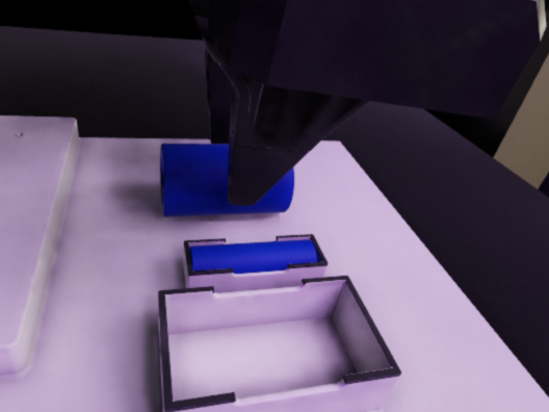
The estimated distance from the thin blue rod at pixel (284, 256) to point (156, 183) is 8.7 cm.
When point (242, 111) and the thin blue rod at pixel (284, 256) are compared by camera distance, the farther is the thin blue rod at pixel (284, 256).
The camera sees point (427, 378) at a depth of 14.2 cm.
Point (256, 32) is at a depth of 6.7 cm.
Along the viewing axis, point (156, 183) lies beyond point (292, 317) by 5.9 cm.
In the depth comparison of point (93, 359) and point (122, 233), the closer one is point (93, 359).
